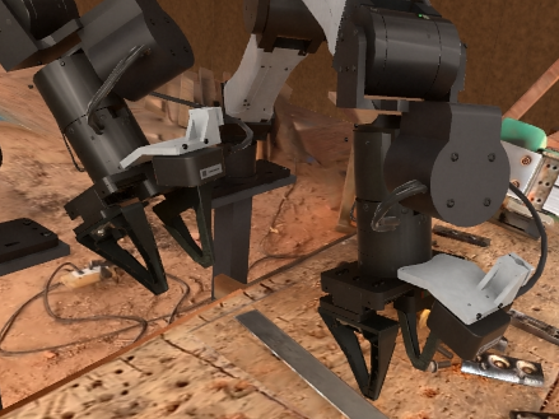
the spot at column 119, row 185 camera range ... 47.4 cm
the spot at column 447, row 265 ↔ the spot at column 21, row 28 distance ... 36.7 cm
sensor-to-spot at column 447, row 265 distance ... 37.6 cm
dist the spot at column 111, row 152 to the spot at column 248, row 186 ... 40.3 cm
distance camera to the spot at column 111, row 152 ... 49.2 cm
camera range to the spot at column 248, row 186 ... 88.4 cm
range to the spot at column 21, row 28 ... 46.9 cm
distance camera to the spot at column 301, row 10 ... 57.5 cm
